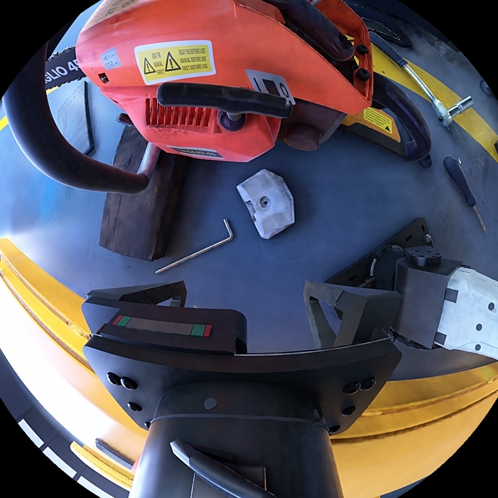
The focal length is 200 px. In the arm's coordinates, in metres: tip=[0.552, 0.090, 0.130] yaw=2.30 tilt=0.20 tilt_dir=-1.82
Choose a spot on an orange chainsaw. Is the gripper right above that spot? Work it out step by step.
Orange chainsaw: pixel (178, 126)
Where the gripper would land: (257, 257)
Gap right in the image ≈ -0.053 m
Gap up in the image ≈ 0.129 m
Image right, in the arm's axes = (cos(yaw), sin(yaw)) = (cos(2.30), sin(2.30)) = (-0.666, 0.746)
Image up, in the arm's axes = (-sin(yaw), cos(yaw)) = (-0.746, -0.666)
Move = gap right × image right + gap up × image up = -0.053 × (-0.666, 0.746) + 0.129 × (-0.746, -0.666) = (-0.061, -0.125) m
Target = tip + move = (0.552, 0.090) + (-0.061, -0.125) = (0.491, -0.035) m
Length of the move = √((-0.061)² + (-0.125)²) = 0.139 m
Lined up (within 0.02 m)? 0.139 ≥ 0.02, so no
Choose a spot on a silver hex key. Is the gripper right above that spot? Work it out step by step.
Silver hex key: pixel (191, 256)
Where the gripper would land: (257, 257)
Gap right in the image ≈ -0.096 m
Gap up in the image ≈ 0.000 m
Image right, in the arm's axes = (cos(yaw), sin(yaw)) = (cos(2.30), sin(2.30)) = (-0.666, 0.746)
Image up, in the arm's axes = (-sin(yaw), cos(yaw)) = (-0.746, -0.666)
Move = gap right × image right + gap up × image up = -0.096 × (-0.666, 0.746) + 0.000 × (-0.746, -0.666) = (0.064, -0.072) m
Target = tip + move = (0.552, 0.090) + (0.064, -0.072) = (0.616, 0.018) m
Length of the move = √(0.064² + (-0.072)²) = 0.096 m
Lined up (within 0.02 m)? 0.096 ≥ 0.02, so no
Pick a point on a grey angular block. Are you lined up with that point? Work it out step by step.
Grey angular block: pixel (265, 191)
Where the gripper would land: (257, 257)
Gap right in the image ≈ 0.011 m
Gap up in the image ≈ 0.088 m
Image right, in the arm's axes = (cos(yaw), sin(yaw)) = (cos(2.30), sin(2.30)) = (-0.666, 0.746)
Image up, in the arm's axes = (-sin(yaw), cos(yaw)) = (-0.746, -0.666)
Move = gap right × image right + gap up × image up = 0.011 × (-0.666, 0.746) + 0.088 × (-0.746, -0.666) = (-0.073, -0.050) m
Target = tip + move = (0.552, 0.090) + (-0.073, -0.050) = (0.479, 0.040) m
Length of the move = √((-0.073)² + (-0.050)²) = 0.088 m
Lined up (within 0.02 m)? 0.088 ≥ 0.02, so no
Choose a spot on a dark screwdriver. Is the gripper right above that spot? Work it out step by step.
Dark screwdriver: pixel (457, 172)
Where the gripper would land: (257, 257)
Gap right in the image ≈ 0.353 m
Gap up in the image ≈ 0.153 m
Image right, in the arm's axes = (cos(yaw), sin(yaw)) = (cos(2.30), sin(2.30)) = (-0.666, 0.746)
Image up, in the arm's axes = (-sin(yaw), cos(yaw)) = (-0.746, -0.666)
Move = gap right × image right + gap up × image up = 0.353 × (-0.666, 0.746) + 0.153 × (-0.746, -0.666) = (-0.349, 0.161) m
Target = tip + move = (0.552, 0.090) + (-0.349, 0.161) = (0.203, 0.251) m
Length of the move = √((-0.349)² + 0.161²) = 0.384 m
Lined up (within 0.02 m)? 0.384 ≥ 0.02, so no
